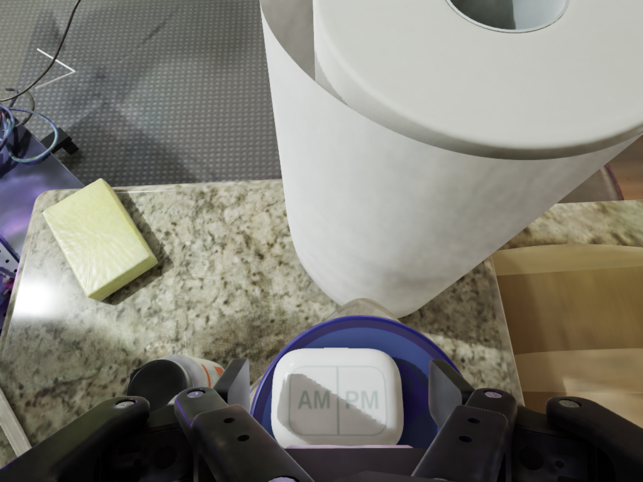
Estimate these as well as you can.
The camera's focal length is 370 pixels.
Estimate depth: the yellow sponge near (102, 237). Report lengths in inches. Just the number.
15.0
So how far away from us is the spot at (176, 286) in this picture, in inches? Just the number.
15.1
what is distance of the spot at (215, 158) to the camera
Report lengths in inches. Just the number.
61.8
